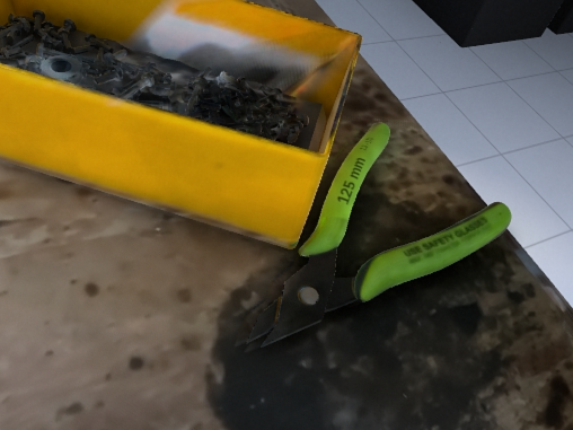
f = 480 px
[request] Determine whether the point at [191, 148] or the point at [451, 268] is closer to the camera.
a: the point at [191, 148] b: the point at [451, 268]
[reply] a
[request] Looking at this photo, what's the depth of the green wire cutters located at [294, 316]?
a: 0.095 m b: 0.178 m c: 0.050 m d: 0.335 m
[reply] b
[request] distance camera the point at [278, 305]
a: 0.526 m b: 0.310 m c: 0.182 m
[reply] c
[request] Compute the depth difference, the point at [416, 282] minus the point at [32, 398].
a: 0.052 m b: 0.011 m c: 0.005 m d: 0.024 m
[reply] a
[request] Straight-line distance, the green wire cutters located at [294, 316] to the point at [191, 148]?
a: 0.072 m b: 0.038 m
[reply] a
